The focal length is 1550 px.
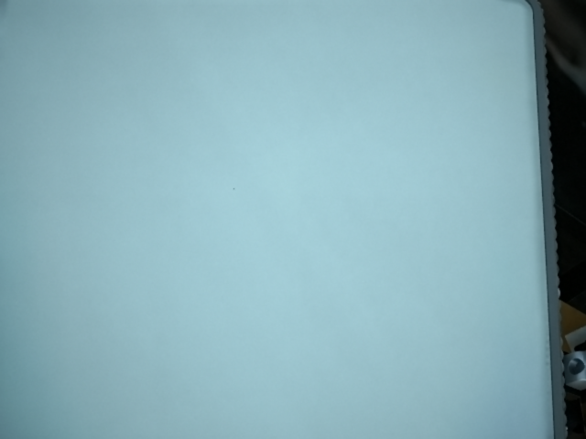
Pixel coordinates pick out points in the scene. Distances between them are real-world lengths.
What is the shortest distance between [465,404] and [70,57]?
0.23m

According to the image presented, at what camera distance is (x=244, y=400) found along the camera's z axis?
625mm

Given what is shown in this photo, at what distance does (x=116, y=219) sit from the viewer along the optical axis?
651 millimetres

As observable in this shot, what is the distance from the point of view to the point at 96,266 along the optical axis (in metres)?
0.64

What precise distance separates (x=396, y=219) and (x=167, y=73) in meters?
0.12

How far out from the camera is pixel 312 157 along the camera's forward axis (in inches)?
27.32

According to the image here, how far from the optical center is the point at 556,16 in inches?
45.21

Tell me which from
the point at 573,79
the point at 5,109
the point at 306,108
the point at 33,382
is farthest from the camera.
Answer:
the point at 573,79

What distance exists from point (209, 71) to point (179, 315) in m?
0.12

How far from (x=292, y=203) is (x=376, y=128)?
62mm

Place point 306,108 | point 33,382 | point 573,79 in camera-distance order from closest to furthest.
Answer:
point 33,382 → point 306,108 → point 573,79

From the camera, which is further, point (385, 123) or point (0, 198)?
point (385, 123)

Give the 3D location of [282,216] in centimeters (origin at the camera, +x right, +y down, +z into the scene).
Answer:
(-0.5, -0.1, 67.4)

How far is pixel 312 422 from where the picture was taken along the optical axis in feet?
2.06

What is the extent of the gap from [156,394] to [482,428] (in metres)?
0.14

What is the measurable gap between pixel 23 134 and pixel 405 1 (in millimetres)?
207

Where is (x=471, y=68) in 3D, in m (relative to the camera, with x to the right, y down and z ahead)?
(0.086, -0.073, 0.745)

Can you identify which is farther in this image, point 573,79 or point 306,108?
point 573,79

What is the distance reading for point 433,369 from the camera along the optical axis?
65.6cm

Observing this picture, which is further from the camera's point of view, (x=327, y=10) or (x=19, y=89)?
(x=327, y=10)

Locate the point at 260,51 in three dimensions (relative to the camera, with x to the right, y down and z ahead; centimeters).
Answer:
(-1.5, -7.8, 71.6)

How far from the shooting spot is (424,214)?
0.69 m

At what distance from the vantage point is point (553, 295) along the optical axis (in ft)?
2.26
